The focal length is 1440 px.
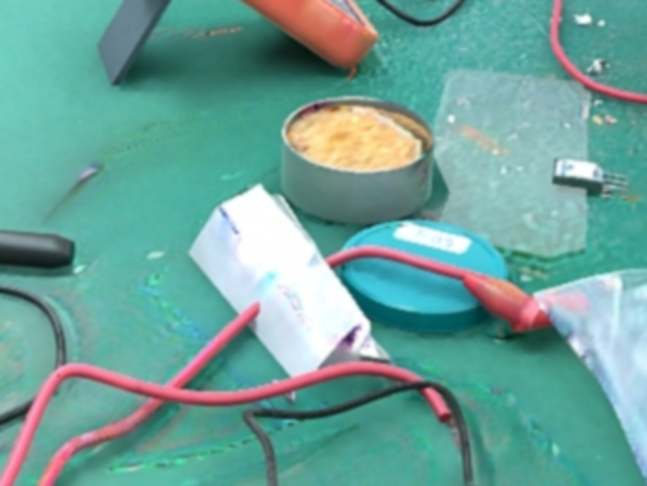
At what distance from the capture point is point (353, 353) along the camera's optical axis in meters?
0.503

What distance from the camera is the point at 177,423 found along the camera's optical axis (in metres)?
0.481

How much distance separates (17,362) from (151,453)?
0.227ft

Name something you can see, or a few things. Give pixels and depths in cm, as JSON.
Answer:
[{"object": "clear plastic sheet", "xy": [523, 199], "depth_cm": 60.8}]

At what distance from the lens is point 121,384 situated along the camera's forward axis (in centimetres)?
46.6

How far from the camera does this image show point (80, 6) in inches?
30.16

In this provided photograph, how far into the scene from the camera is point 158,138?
0.647 metres

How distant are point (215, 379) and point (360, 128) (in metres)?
0.157

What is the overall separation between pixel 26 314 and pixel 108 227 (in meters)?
0.066

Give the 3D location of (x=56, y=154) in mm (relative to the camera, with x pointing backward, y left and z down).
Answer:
(-631, 117, -38)

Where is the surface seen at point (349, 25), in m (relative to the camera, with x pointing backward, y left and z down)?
(-0.688, -0.012, -0.104)

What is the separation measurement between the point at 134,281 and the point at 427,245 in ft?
0.374

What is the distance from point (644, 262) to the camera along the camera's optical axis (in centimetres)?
57.5

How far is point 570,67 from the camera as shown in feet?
2.331

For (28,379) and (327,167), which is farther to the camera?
(327,167)

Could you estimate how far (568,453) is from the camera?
0.475 meters
